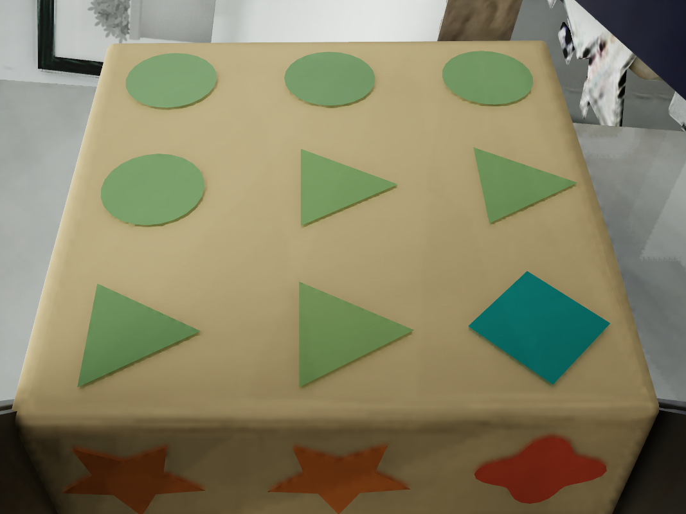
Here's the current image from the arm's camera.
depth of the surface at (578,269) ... 87 millimeters.
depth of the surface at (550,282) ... 86 millimeters.
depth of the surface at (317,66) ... 109 millimeters.
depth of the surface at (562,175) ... 97 millimeters.
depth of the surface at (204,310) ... 83 millimeters.
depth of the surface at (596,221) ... 92 millimeters.
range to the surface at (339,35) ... 201 millimeters.
